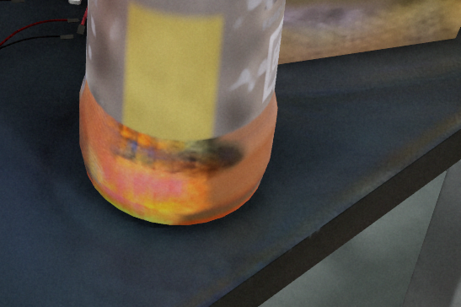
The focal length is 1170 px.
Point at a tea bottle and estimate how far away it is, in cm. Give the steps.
Location: (143, 78)
Edge pixels: (80, 86), (276, 101)
Size in the image = √((276 − 80)² + (101 − 86)²) = 197 px
True size ≈ 6.1 cm
Distance from the camera = focal length × true size ÷ size in the image = 1170 × 6.1 ÷ 197 = 36.2 cm
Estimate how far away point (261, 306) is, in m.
1.29
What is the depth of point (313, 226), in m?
0.39
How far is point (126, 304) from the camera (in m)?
0.36
